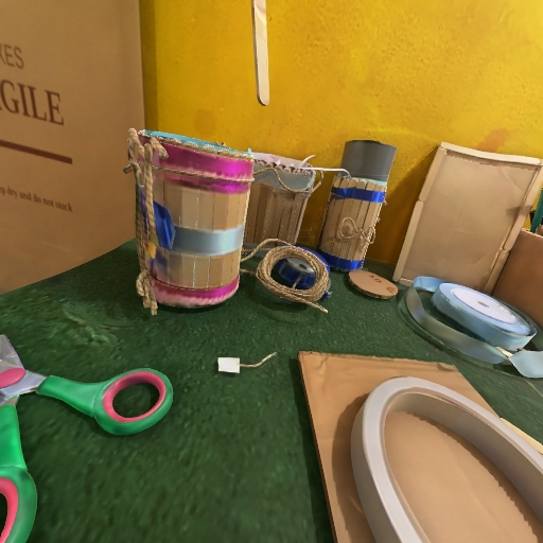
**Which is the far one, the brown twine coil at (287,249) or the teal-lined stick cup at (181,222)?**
brown twine coil

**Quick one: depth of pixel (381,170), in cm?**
25.2

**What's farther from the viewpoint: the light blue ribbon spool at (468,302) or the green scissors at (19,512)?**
light blue ribbon spool

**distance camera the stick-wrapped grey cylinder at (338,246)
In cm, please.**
28.8

